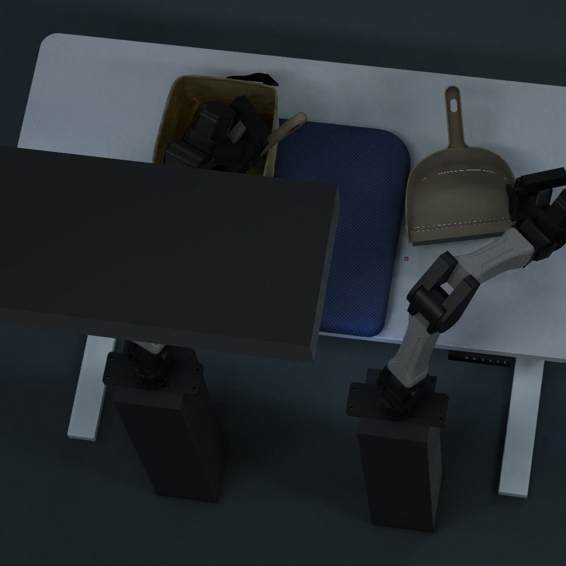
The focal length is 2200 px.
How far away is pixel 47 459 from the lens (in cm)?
510.3

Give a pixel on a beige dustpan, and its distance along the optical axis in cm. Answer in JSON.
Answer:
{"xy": [444, 191], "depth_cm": 442.5}

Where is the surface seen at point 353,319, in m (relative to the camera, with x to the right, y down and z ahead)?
(0.140, 0.072, 4.350)

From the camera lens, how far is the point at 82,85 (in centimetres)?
465.0

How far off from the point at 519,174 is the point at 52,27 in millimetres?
1553

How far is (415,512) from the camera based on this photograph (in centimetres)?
482.8

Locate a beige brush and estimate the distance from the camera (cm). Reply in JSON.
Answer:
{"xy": [278, 133], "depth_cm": 418.6}

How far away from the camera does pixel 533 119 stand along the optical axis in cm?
453.3

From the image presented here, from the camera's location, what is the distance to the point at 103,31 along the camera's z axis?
552.0 centimetres

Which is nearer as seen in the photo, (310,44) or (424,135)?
(424,135)

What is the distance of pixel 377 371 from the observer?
4.416m

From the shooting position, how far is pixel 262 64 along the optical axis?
4.633m

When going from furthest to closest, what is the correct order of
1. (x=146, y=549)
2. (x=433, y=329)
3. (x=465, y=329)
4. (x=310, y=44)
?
(x=310, y=44)
(x=146, y=549)
(x=465, y=329)
(x=433, y=329)

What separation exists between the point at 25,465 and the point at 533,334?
53.71 inches

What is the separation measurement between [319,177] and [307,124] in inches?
4.91

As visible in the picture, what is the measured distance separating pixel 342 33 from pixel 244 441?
1086 millimetres

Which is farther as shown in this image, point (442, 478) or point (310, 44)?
point (310, 44)

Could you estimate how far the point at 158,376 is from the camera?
4.366 m

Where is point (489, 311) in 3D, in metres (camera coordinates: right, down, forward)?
(0.413, 0.057, 4.381)
